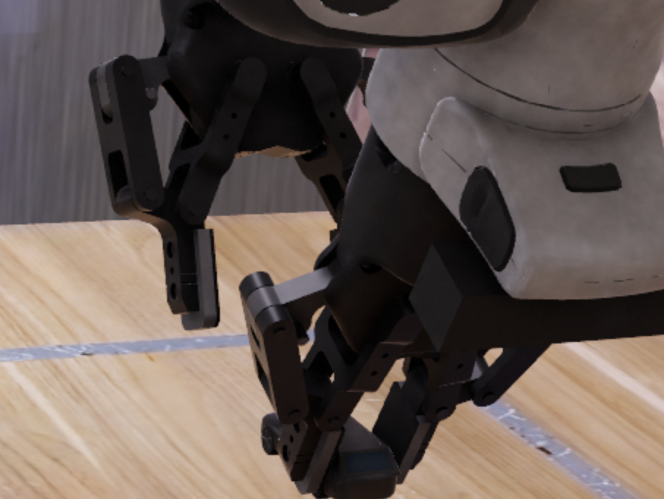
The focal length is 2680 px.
- depth to the spot at (x=502, y=366) (feet): 3.2
- true distance the spot at (x=170, y=404) to the spot at (x=198, y=253) (feet): 1.4
- camera-to-spot at (x=235, y=383) distance (feet): 4.8
- measured depth of the spot at (x=198, y=253) (feet): 3.3
- greater camera distance (the spot at (x=137, y=82), the spot at (x=647, y=483)): spot at (x=647, y=483)
- measured depth of the spot at (x=41, y=165) (feet): 9.9
- estimated 3D distance, the spot at (x=137, y=82) to the spot at (x=647, y=483) (feet): 1.6
- the spot at (x=170, y=404) distance from viewpoint (feet): 4.7
